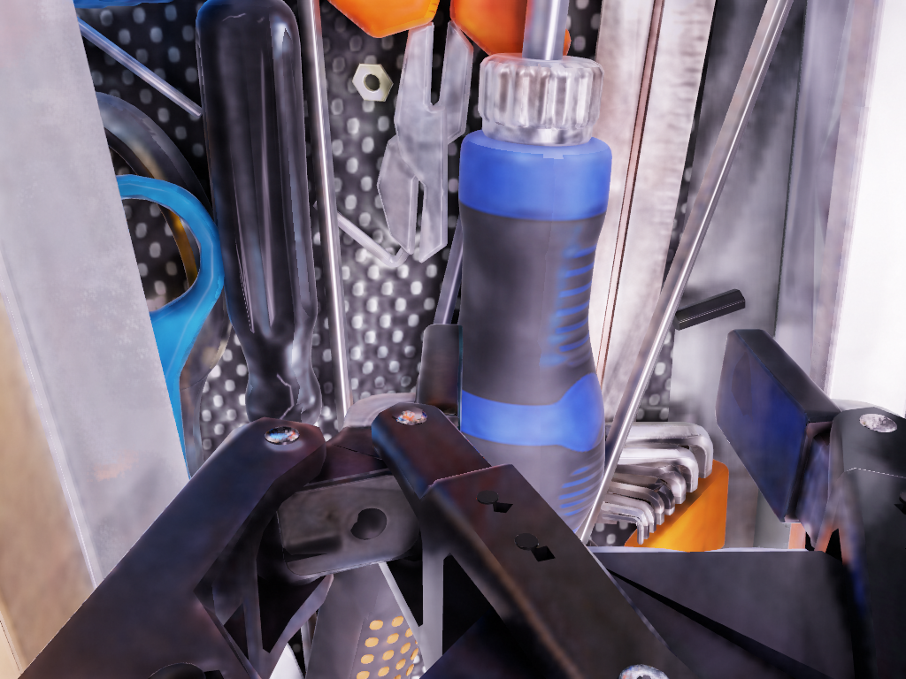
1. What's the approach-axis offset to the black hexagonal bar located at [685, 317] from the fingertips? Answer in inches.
1.5 inches.
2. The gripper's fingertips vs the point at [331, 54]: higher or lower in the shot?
Lower.
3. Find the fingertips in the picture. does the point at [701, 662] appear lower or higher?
Lower.
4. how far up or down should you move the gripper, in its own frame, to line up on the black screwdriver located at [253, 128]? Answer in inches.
Up: 1.8 inches.
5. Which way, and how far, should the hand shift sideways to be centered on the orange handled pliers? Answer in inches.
Left: 0.9 inches.
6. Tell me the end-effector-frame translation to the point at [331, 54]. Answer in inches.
Left: 2.2 inches, up: 2.4 inches, forward: 1.8 inches.
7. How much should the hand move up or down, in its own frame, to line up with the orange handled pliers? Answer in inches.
Up: 2.6 inches.
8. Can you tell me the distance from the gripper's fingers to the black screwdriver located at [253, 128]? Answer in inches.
3.5 inches.
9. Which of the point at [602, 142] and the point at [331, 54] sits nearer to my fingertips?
The point at [602, 142].
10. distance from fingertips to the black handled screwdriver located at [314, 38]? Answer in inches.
3.7 inches.
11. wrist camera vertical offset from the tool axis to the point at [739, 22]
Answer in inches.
Up: 2.6 inches.
